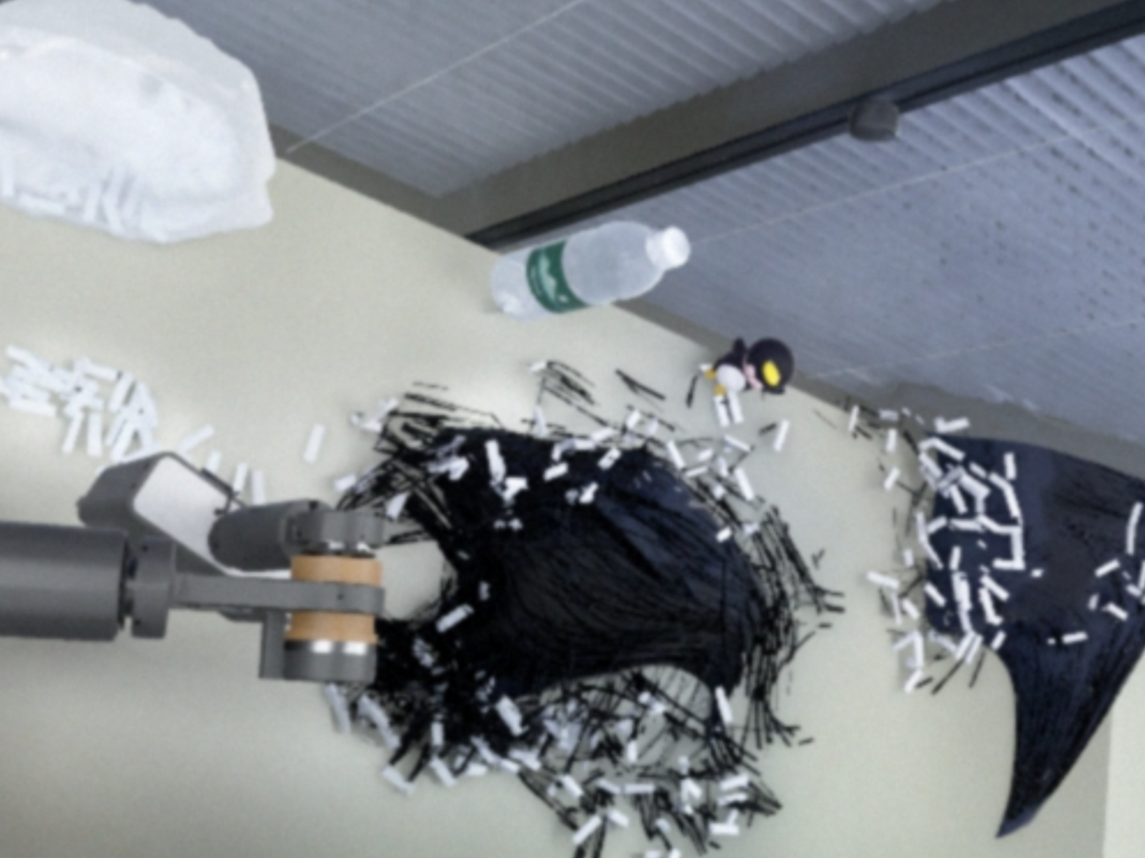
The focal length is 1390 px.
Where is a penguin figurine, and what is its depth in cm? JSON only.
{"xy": [735, 370], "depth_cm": 144.4}
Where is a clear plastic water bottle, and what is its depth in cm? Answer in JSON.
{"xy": [571, 266], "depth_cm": 118.9}
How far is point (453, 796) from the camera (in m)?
1.217
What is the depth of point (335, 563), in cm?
77.3
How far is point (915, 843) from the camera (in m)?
1.653
